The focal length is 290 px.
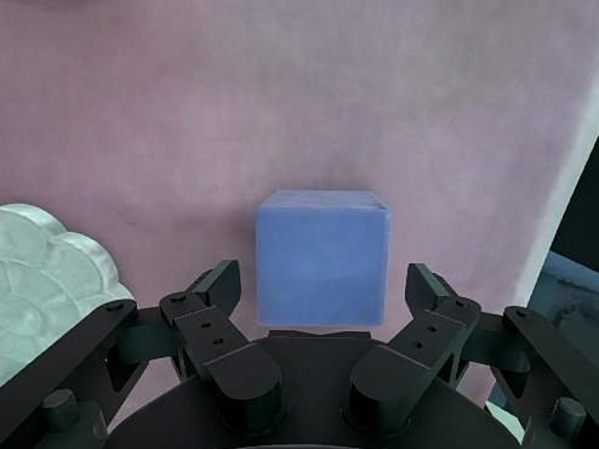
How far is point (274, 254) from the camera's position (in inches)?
6.11

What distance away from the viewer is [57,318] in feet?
0.815

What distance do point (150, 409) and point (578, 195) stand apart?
36.7cm

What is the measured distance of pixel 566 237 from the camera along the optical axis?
0.259 m

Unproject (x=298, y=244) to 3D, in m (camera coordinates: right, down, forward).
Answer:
(0.001, 0.012, 0.152)

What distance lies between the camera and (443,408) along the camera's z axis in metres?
0.055

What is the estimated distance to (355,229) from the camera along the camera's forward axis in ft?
0.483

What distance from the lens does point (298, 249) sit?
0.153 meters

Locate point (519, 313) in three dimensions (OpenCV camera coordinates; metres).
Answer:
(0.073, 0.030, 0.085)

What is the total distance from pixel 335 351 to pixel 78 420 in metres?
0.060

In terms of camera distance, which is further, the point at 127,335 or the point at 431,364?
the point at 127,335

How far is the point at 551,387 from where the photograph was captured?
0.203 ft

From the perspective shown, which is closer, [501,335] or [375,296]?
[501,335]

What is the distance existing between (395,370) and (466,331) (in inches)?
1.50

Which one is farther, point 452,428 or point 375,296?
point 375,296

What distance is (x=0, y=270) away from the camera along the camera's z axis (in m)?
0.242

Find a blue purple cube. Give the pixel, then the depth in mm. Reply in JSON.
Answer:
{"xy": [301, 255], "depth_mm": 154}

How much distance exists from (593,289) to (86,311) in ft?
1.866
